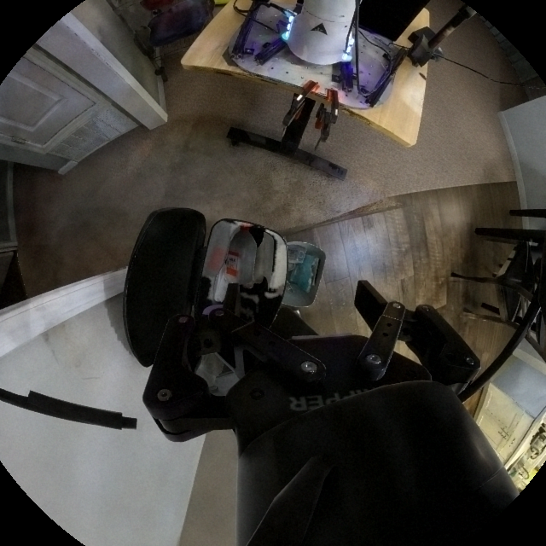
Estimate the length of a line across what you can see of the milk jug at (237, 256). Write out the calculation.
Physical size ≈ 11.8 cm
Endpoints: (227, 255), (255, 259)
Size in the image = sqrt((255 - 227)^2 + (259 - 255)^2) = 28 px
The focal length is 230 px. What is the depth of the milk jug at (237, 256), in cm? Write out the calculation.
Depth = focal length * physical size / size in the image = 230 * 11.8 / 28 = 96.9 cm
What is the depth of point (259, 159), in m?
1.156
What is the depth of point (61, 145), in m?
0.800
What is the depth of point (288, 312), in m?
1.187
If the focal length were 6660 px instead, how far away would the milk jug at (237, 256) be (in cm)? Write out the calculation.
Depth = focal length * physical size / size in the image = 6660 * 11.8 / 28 = 2806.7 cm
